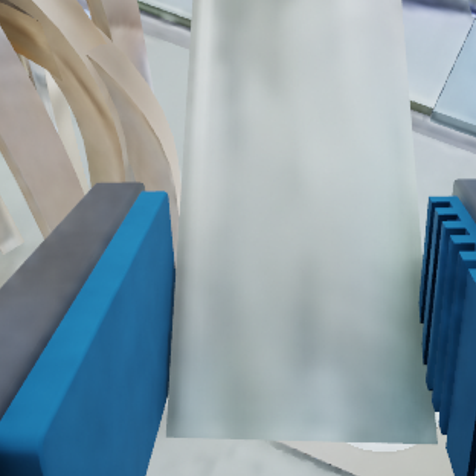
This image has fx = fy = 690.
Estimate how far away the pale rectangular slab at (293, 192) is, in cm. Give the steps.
Physical size ~ 3.1 cm
Edges: (181, 192), (416, 192)
Size in the image = 416 - 181 = 235 px
Distance from the camera = focal length * physical size / size in the image = 690 * 3.1 / 235 = 9.1 cm
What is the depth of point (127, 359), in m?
0.06
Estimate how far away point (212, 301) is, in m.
0.08
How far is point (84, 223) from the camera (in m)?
0.07
